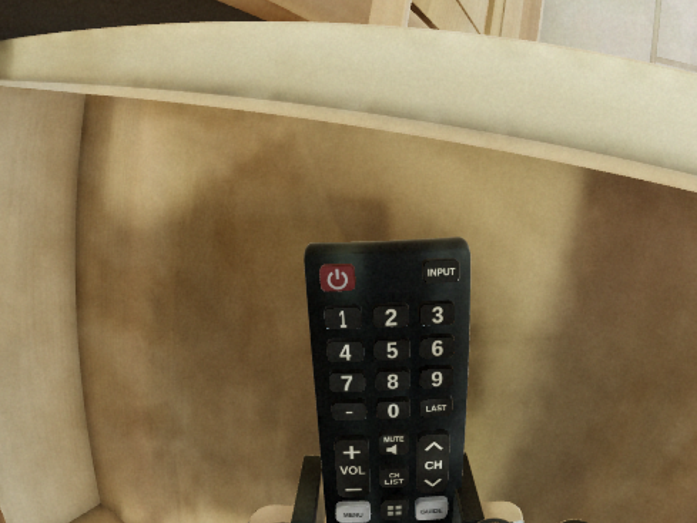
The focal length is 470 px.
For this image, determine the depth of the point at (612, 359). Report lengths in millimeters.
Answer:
151 millimeters
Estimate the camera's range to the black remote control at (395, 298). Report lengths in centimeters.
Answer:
11.7 centimeters
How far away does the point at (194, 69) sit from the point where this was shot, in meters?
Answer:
0.058 meters
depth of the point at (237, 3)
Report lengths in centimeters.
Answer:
13.4 centimeters
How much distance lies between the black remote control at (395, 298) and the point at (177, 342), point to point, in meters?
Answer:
0.165 meters
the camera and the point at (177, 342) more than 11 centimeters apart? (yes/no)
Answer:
Yes
